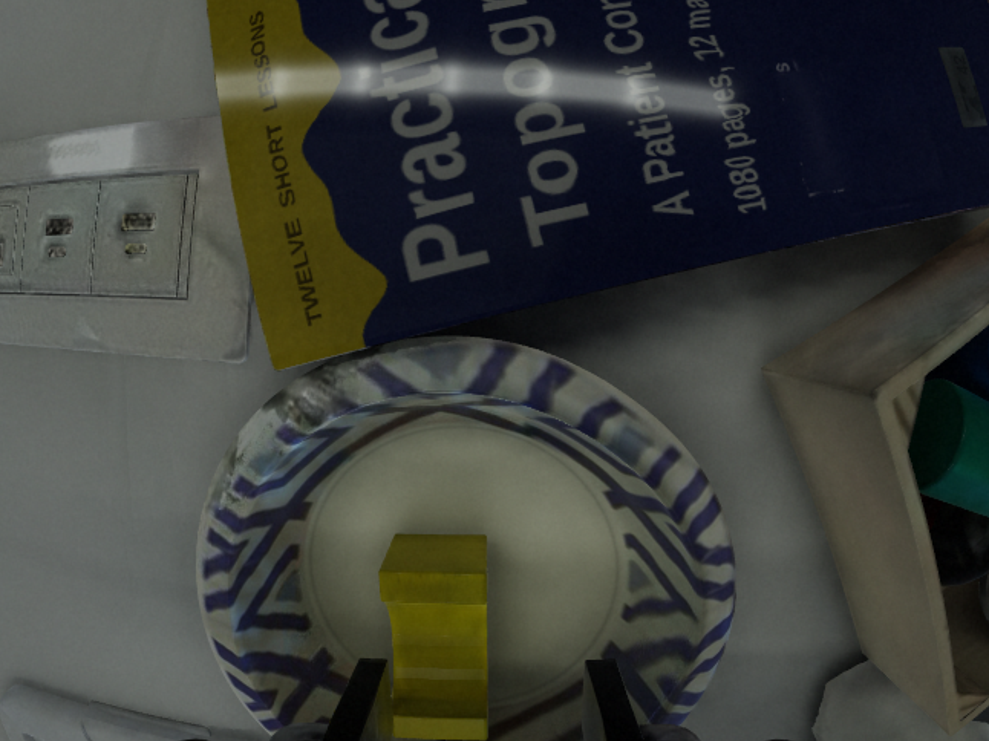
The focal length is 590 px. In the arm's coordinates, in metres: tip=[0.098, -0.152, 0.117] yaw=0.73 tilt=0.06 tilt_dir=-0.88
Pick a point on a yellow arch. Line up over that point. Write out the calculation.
Yellow arch: pixel (432, 660)
Spot straight below the gripper: (488, 597)
Offset right in the picture ~ -0.016 m
Offset up in the picture ~ -0.014 m
Picture right, in the arm's axes = (cos(yaw), sin(yaw)) = (cos(0.73), sin(0.73)) = (0.745, 0.667)
Picture up, in the arm's axes = (-sin(yaw), cos(yaw)) = (-0.667, 0.745)
Move = offset right * picture right + offset up * picture up = -0.016 * (0.745, 0.667) + (-0.014) * (-0.667, 0.745) = (-0.003, -0.021) m
New position = tip + move = (0.098, -0.152) + (-0.003, -0.021) = (0.095, -0.173) m
Distance to move = sqrt((-0.003)**2 + (-0.021)**2) = 0.021 m
Already lined up (within 0.02 m)? 0.021 >= 0.02, so no
